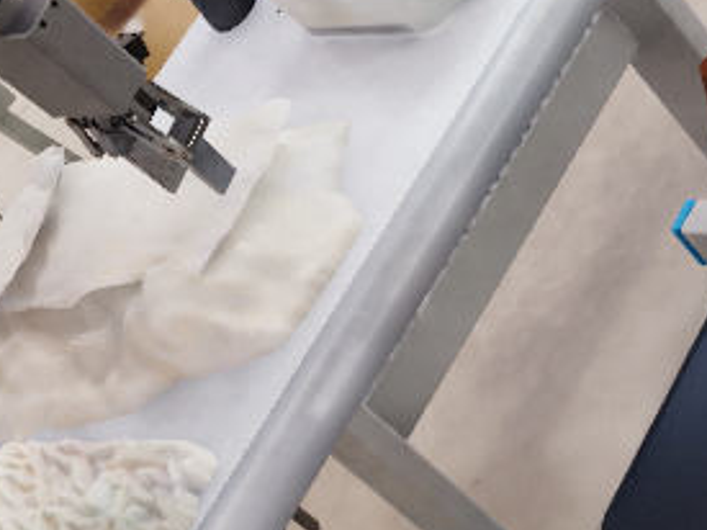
(1) Estimate the distance from the camera to pixel (55, 479). Give it in cm.
Solution: 125.1 centimetres
(2) Say how far pixel (163, 454) is from pixel (281, 328). Give it in cm.
Solution: 12.7 centimetres
(3) Say how far pixel (142, 3) is from pixel (55, 479). Give it in cm.
Solution: 184.1 centimetres
(4) Is pixel (163, 454) further back in the scene than pixel (142, 3)? Return a boolean.
Solution: False
(5) For this image, is the camera closer to pixel (8, 63) or not, when compared with pixel (55, 369)? Return a boolean.
Solution: True
